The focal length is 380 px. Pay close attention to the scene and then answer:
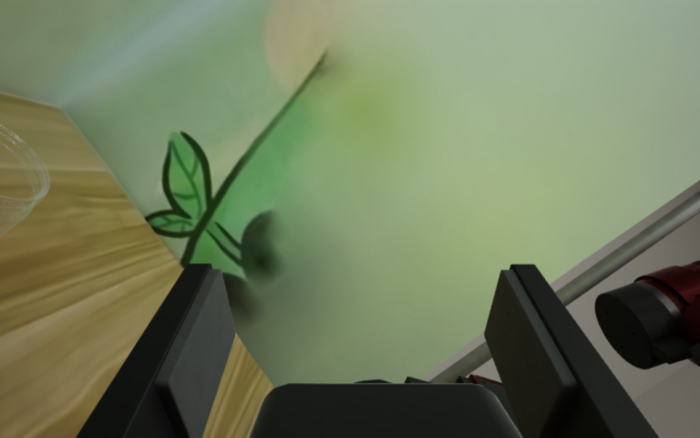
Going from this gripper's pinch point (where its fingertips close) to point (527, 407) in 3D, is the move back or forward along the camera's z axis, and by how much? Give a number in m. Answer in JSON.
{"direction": "back", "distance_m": 0.023}

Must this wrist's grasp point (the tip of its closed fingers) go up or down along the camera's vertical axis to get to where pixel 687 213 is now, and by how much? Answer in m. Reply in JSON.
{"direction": "up", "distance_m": 0.033}

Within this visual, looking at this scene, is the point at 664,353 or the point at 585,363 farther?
the point at 664,353

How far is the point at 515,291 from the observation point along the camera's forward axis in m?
0.098

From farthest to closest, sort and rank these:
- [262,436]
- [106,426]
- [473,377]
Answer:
1. [473,377]
2. [106,426]
3. [262,436]

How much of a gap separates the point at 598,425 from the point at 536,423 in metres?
0.019

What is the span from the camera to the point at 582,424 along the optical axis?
0.074 metres

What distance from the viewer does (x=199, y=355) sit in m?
0.091

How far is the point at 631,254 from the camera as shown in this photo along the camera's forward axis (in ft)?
1.656

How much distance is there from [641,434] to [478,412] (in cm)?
5.5

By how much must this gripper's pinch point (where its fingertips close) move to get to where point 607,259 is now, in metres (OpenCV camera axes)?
(0.343, 0.029, 0.399)

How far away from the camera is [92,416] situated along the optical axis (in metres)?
0.069

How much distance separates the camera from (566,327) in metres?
0.087

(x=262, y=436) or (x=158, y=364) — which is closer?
(x=262, y=436)

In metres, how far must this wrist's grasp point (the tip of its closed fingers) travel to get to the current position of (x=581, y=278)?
0.509

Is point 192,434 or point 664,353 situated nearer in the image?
point 192,434

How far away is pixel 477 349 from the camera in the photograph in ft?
1.736

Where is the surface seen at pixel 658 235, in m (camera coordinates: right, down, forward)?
(0.406, 0.022, 0.502)

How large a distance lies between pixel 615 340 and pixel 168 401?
0.591m

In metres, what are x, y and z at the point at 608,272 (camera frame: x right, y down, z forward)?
(0.344, 0.071, 0.507)

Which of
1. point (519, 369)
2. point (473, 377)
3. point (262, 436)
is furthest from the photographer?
point (473, 377)

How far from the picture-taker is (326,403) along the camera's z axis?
1.36 inches

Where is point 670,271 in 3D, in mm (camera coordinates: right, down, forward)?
(402, 66, 479)

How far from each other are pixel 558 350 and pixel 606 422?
0.053 feet

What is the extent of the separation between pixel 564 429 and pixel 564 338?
0.060 ft

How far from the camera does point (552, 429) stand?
0.273 feet

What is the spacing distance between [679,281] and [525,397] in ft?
1.676
